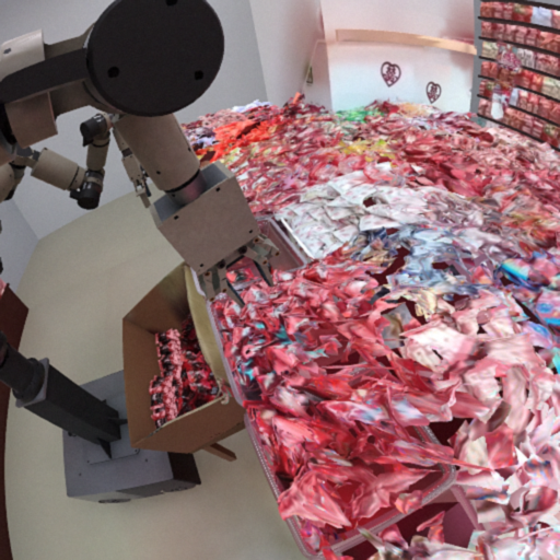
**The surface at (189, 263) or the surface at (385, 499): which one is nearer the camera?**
The surface at (385, 499).

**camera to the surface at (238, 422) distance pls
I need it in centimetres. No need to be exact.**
Roughly 58 cm.

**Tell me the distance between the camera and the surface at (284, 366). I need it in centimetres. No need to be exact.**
Roughly 30 cm.

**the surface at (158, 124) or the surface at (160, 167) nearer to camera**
The surface at (158, 124).

